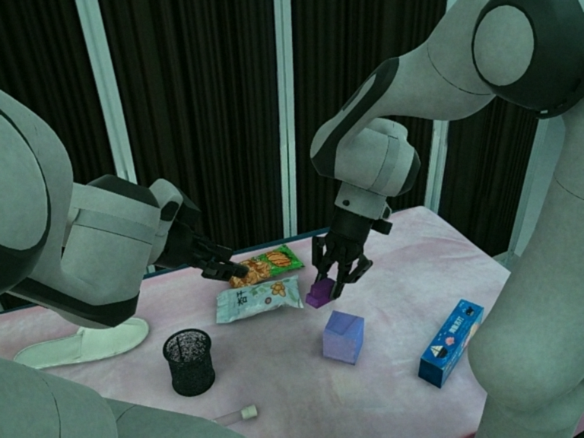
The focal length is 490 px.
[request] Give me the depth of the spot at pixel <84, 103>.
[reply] Estimated at 1.293 m.
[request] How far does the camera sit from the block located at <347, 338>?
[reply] Depth: 0.956 m.
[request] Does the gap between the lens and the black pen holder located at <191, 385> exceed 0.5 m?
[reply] yes
